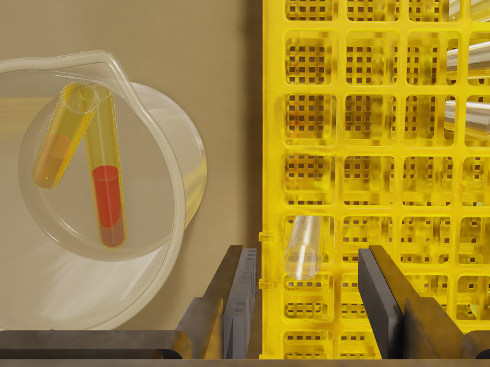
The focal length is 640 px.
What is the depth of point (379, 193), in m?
0.24
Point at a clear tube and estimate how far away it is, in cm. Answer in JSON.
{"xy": [298, 266], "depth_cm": 21.6}
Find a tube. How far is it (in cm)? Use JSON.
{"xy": [481, 60], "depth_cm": 20.3}
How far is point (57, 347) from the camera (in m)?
0.08
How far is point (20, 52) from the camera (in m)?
0.27
